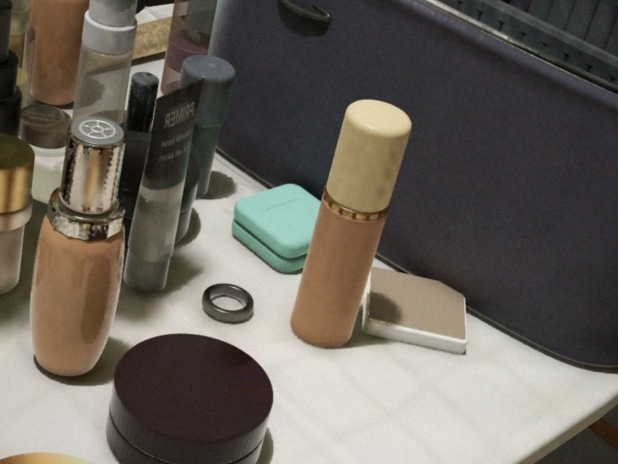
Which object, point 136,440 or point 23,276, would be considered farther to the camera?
point 23,276

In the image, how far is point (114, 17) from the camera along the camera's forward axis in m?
0.745

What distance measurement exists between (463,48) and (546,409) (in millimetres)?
197

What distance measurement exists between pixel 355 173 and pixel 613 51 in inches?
11.91

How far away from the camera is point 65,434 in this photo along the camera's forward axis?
1.875 ft

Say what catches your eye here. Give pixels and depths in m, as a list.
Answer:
- metal ring [217,287]: 0.678 m
- dark maroon compact [202,391]: 0.564 m
- glass foundation bottle [93,270]: 0.563 m

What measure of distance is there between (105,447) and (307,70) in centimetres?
26.7

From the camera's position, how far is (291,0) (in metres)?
0.725

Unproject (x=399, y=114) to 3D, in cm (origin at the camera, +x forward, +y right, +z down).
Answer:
(60.8, 4.4, -5.7)

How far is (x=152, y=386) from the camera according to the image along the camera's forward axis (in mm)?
560

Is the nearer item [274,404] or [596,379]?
[274,404]

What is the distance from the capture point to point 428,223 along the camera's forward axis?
71.1 centimetres

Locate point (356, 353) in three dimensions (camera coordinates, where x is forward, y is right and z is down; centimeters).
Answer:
(66.6, 2.5, 6.5)

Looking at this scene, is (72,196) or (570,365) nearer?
(72,196)

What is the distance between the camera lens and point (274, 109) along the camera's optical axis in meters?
0.758

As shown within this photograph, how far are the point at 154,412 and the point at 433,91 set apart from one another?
246 mm

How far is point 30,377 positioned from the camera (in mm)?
598

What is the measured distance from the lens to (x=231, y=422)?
0.552 meters
